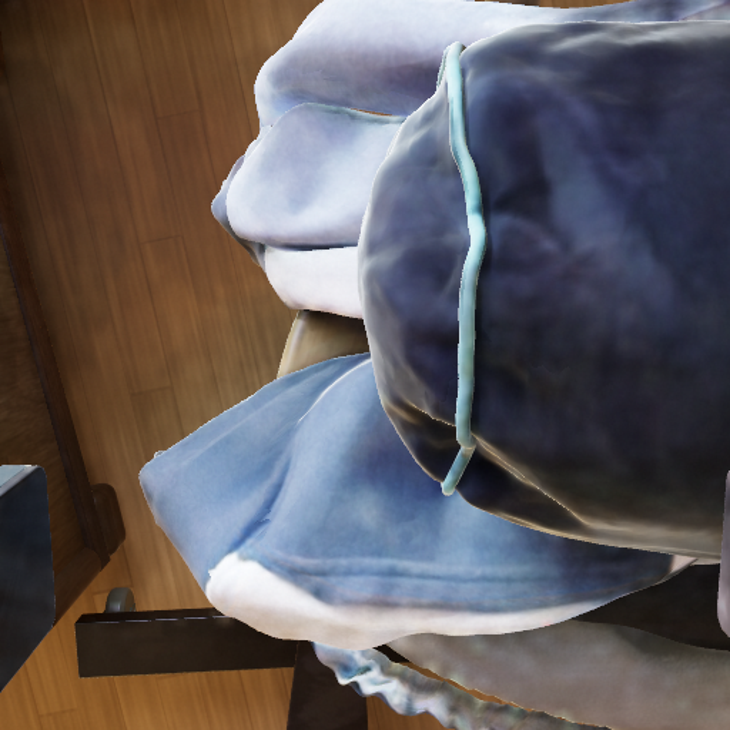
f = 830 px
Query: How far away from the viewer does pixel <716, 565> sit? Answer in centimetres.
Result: 49
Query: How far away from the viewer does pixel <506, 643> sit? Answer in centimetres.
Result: 65
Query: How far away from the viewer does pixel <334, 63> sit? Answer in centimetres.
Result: 36
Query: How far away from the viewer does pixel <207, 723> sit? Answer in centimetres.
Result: 115
